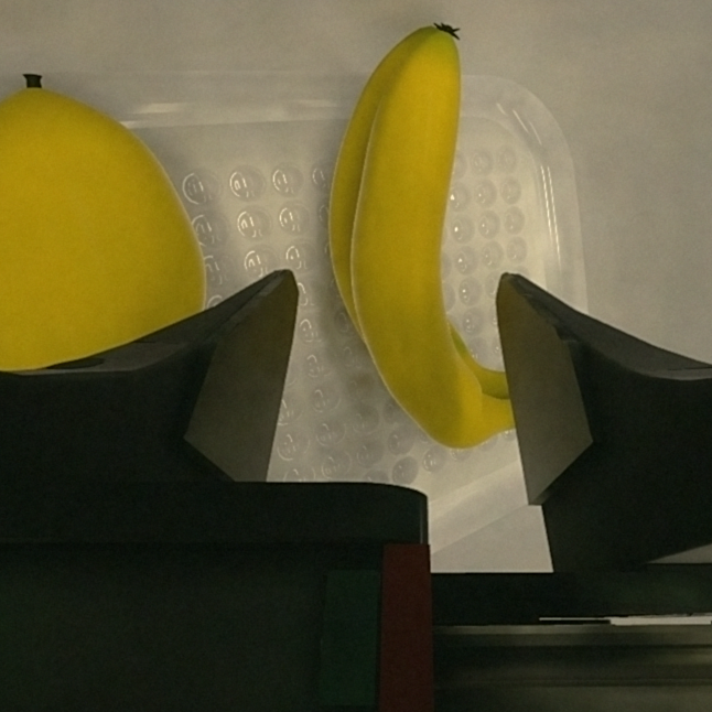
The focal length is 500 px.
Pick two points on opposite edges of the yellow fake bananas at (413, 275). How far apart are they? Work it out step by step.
Physical span ≈ 14.4 cm
Edges: (383, 57), (436, 442)
Span in the image = sqrt((436 - 383)^2 + (442 - 57)^2) = 389 px
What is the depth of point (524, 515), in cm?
26.8
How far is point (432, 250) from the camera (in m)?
0.165
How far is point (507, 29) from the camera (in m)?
0.197
